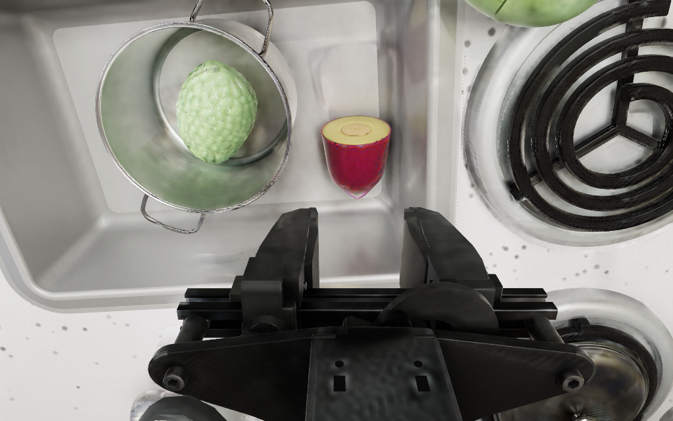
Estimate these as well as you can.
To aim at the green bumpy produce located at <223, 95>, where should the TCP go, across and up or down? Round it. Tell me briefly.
Translate 7 cm to the left and 3 cm up.
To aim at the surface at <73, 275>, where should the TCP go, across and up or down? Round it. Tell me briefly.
Translate 17 cm to the left and 7 cm down.
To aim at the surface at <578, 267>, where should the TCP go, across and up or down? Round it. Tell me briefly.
Translate 13 cm to the right and 6 cm down.
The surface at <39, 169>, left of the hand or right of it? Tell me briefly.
Should be left.
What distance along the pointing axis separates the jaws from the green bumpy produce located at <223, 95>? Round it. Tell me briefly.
That'd be 9 cm.
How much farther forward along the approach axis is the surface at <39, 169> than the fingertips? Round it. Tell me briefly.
11 cm ahead.
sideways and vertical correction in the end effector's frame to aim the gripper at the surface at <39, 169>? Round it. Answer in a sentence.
Move the gripper 18 cm to the left and 1 cm down.
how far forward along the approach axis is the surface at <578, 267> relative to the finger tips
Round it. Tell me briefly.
The surface at <578, 267>: 7 cm.
